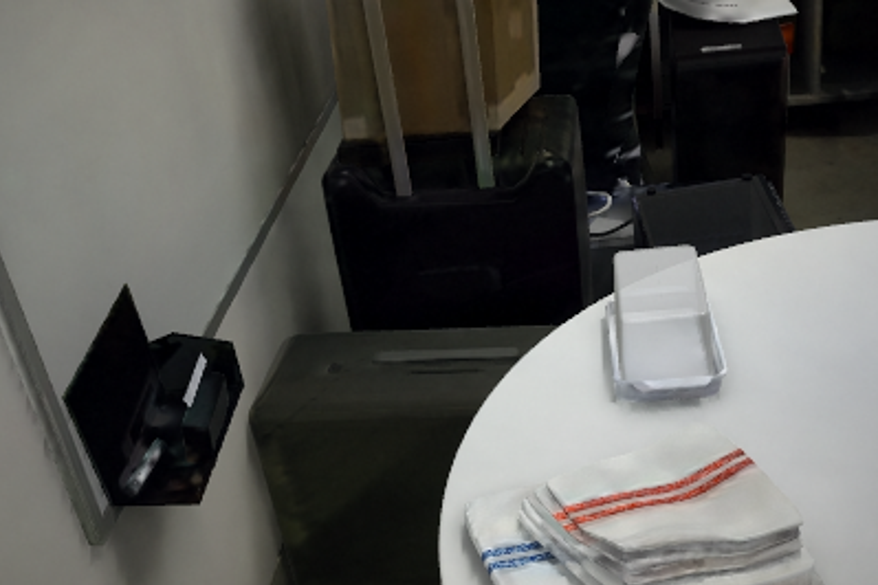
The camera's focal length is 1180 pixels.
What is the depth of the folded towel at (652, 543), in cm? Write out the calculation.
True size ≈ 15.6 cm
Endpoints: (576, 573), (782, 494)
Size in pixels = √((782 − 576)² + (573 − 494)²) = 221 px
Depth = focal length × true size / size in pixels = 1180 × 15.6 / 221 = 83.3 cm
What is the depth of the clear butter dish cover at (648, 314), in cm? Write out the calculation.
True size ≈ 8.0 cm
Endpoints: (614, 317), (708, 309)
Size in pixels = √((708 − 614)² + (317 − 309)²) = 94 px
Depth = focal length × true size / size in pixels = 1180 × 8.0 / 94 = 100.4 cm
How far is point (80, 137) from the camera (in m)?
1.28
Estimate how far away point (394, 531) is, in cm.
182.4
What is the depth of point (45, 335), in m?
1.19
